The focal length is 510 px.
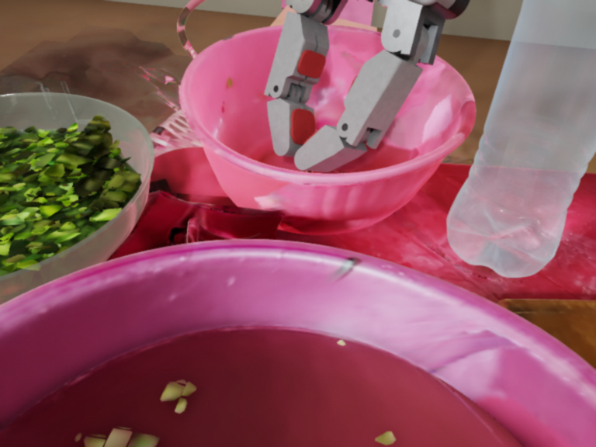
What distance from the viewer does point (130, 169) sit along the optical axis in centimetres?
43.7

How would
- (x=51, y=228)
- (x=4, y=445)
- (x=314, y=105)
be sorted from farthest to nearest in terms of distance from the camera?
1. (x=314, y=105)
2. (x=51, y=228)
3. (x=4, y=445)

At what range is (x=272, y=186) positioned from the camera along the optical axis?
35.9cm

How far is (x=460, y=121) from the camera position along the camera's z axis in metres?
0.405

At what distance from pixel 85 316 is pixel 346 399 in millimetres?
139

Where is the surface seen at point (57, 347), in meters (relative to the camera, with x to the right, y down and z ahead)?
(-0.120, 0.062, 0.256)

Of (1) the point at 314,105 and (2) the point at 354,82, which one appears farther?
(1) the point at 314,105

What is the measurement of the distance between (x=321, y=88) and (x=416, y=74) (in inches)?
6.43

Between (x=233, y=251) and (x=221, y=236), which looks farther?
(x=221, y=236)

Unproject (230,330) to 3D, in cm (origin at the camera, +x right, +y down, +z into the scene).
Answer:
(-3.8, 6.2, 29.3)

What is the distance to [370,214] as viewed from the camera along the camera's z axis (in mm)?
396

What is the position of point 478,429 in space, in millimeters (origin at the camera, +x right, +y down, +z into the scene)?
(89, 102, 254)

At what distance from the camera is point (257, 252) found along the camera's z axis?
0.899ft

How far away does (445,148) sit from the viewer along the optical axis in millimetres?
360

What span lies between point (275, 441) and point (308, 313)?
73 mm

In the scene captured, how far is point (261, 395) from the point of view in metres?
0.264

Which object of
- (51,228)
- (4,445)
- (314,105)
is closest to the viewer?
(4,445)

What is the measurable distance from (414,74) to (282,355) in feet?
0.773

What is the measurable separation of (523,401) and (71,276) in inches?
8.94

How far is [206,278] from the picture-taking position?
27.7cm

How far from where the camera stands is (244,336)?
0.291 metres

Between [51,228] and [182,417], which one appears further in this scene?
[51,228]
